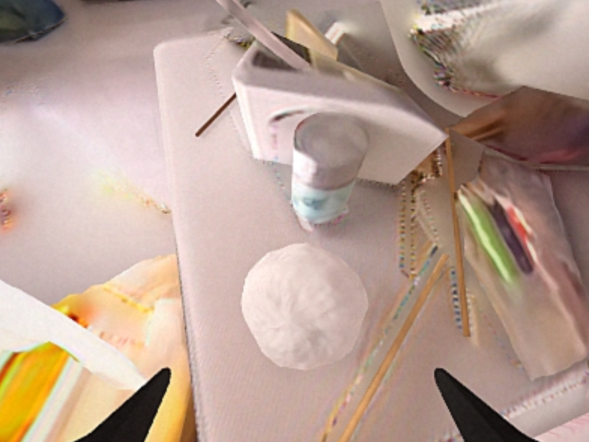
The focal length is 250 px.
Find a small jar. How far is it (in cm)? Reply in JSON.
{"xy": [328, 136], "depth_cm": 14.9}
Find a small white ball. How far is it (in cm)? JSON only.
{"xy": [307, 322], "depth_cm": 10.8}
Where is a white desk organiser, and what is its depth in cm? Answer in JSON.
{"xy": [286, 86], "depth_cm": 16.6}
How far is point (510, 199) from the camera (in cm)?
19.6
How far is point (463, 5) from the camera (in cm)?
16.0
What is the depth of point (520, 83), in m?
0.177
